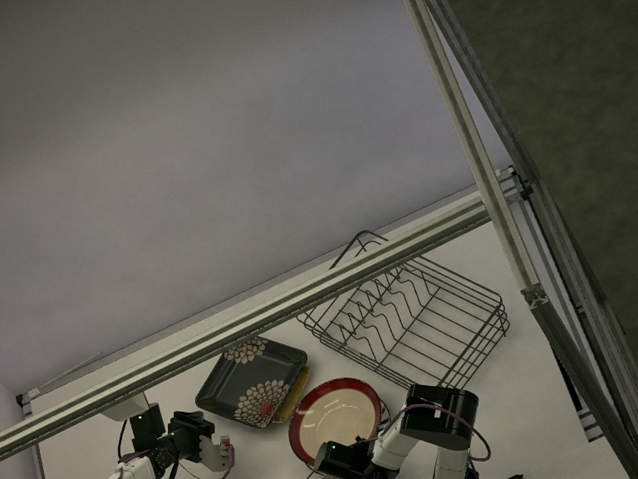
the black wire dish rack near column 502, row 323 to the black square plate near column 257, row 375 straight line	0.54 m
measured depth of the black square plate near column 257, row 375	4.52 m
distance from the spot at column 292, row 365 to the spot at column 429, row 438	0.73 m
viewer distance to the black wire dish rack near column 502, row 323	4.33 m
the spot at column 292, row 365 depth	4.51 m
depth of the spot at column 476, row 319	4.43 m
